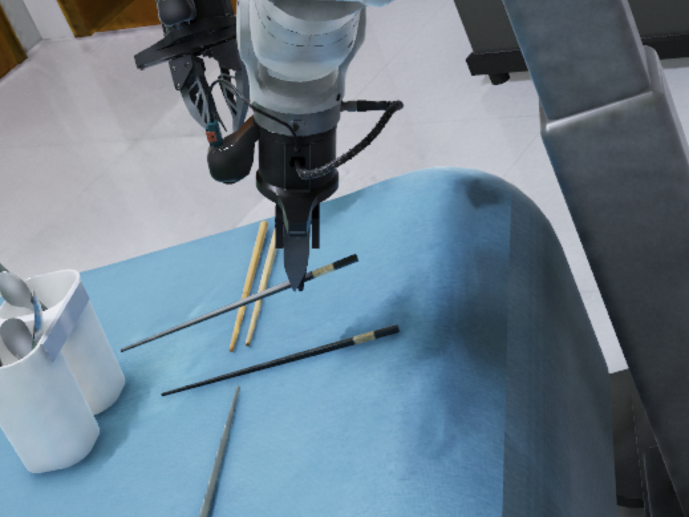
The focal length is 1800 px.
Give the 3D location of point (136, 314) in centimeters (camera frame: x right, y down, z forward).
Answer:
(-21.8, 5.8, 187.6)

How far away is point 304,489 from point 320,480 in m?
0.015

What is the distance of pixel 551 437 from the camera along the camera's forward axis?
158.5 cm

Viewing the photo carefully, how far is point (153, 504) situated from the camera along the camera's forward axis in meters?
1.555

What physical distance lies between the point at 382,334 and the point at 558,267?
0.291 metres

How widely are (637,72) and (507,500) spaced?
425 mm

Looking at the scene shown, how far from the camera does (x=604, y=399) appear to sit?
1.900m

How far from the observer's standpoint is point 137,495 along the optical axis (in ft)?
5.173

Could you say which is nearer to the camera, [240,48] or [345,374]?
[240,48]

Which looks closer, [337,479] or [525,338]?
[337,479]

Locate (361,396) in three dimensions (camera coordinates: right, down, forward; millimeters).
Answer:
(15, 121, 1573)

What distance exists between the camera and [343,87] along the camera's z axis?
152.6 centimetres

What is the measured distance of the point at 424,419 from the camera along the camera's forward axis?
59.82 inches

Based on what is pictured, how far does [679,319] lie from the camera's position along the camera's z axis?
1.746m

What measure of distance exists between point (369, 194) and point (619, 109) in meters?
0.354

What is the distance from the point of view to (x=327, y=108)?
1.515m

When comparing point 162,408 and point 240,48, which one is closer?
point 240,48
